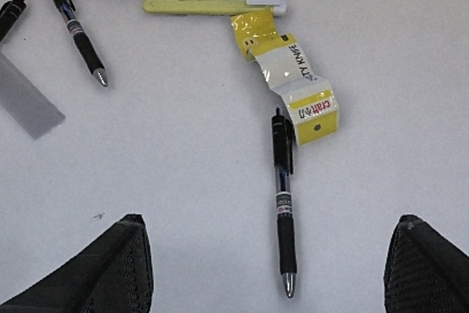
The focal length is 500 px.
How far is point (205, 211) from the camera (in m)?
0.355
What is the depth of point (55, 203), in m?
0.351
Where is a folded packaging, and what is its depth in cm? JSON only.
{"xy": [280, 67], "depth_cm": 38.9}
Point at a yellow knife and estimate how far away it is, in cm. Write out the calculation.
Location: (176, 7)
Endpoints: (142, 7), (286, 7)
Size in pixels = 286 - 142 = 144 px
True size ≈ 12.4 cm
Distance from the camera = focal length · true size / size in pixels = 500 · 12.4 / 144 = 43.1 cm
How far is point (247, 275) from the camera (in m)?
0.334
